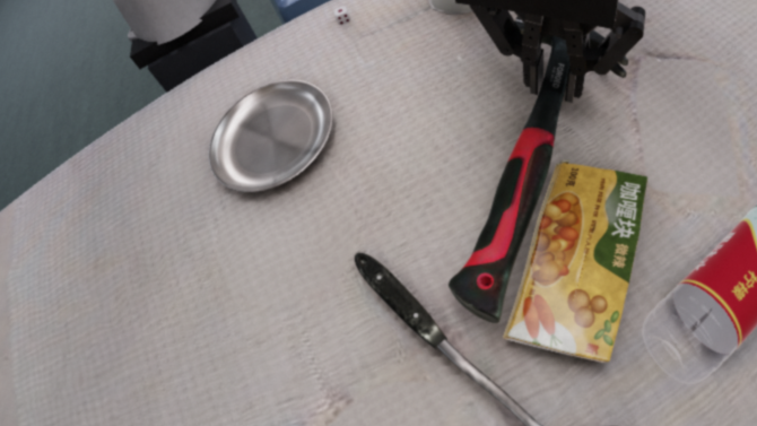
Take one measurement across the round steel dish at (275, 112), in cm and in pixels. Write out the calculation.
Real size ≈ 13.9 cm
Edges: (222, 184), (318, 87)
Size in the image = sqrt((318 - 222)^2 + (184 - 87)^2) = 136 px
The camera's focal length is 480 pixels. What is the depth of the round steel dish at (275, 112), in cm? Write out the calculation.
Depth = focal length * real size / size in the image = 480 * 13.9 / 136 = 49.1 cm
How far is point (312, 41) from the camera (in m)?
0.554
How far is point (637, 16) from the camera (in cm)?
29.9
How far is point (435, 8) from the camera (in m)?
0.536
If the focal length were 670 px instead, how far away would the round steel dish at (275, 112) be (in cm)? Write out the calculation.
Depth = focal length * real size / size in the image = 670 * 13.9 / 136 = 68.5 cm
